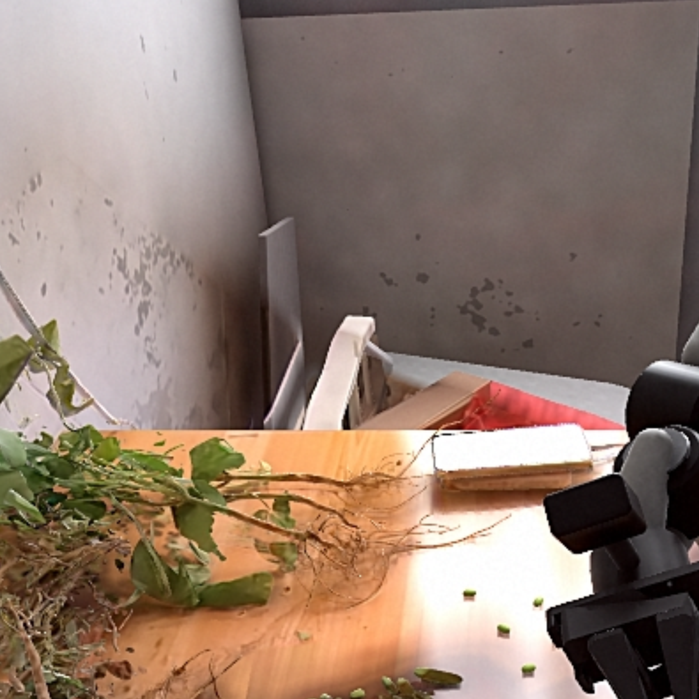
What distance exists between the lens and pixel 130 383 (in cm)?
136.7

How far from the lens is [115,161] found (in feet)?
4.407

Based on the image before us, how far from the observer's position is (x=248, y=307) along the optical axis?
76.76 inches

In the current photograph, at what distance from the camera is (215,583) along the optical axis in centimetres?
88.0

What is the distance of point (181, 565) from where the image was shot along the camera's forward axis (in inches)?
34.68

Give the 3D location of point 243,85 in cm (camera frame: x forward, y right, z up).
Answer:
(195.1, -18.8, 47.0)

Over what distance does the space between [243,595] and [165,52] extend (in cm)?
92.3

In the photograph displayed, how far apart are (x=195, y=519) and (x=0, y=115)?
45.0cm

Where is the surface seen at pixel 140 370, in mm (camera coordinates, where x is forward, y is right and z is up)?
(1405, -270, -29)

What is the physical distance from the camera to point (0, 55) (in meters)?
1.063

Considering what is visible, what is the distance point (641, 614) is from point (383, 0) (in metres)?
1.552

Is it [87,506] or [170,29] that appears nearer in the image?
[87,506]

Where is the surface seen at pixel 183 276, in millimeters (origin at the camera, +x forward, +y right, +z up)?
(1587, -242, 105)

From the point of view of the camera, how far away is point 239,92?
6.320 feet

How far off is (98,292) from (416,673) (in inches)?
26.74

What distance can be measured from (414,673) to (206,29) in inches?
48.96

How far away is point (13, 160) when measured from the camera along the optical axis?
1.080 metres

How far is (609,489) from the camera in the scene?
0.508 metres

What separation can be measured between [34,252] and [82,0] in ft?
1.076
